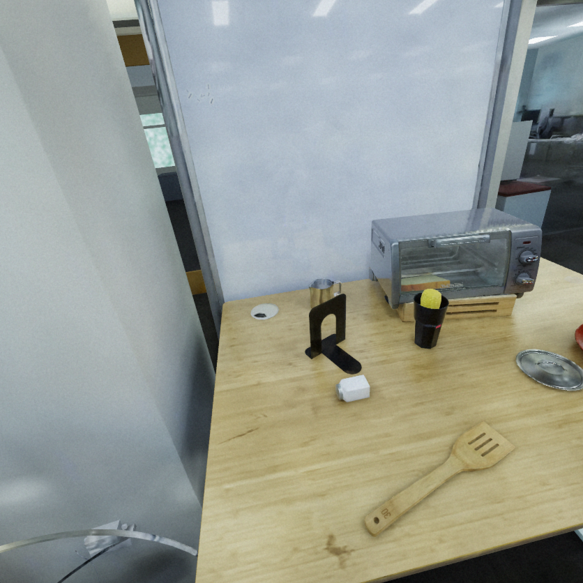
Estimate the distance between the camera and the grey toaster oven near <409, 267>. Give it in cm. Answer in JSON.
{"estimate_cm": 76.2}
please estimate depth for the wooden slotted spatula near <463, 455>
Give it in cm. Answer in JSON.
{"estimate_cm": 51.6}
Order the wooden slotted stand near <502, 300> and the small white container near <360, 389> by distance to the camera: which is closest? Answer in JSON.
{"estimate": "small white container"}
